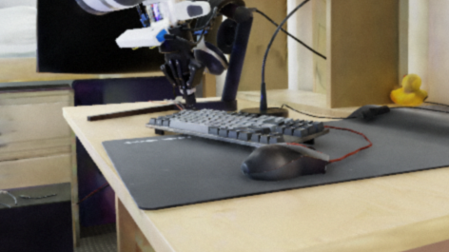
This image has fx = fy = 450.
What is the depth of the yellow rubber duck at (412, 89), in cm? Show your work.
Actual size ≈ 7.8 cm
Opposite edges: (401, 104), (421, 79)
Size in the image = √((421 - 401)² + (104 - 79)²) = 32 px
Distance = focal length × actual size / size in the image = 450 × 7.8 / 32 = 109.7 cm
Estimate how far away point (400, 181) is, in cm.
54.3
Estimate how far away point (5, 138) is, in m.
2.022
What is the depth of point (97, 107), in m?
1.407
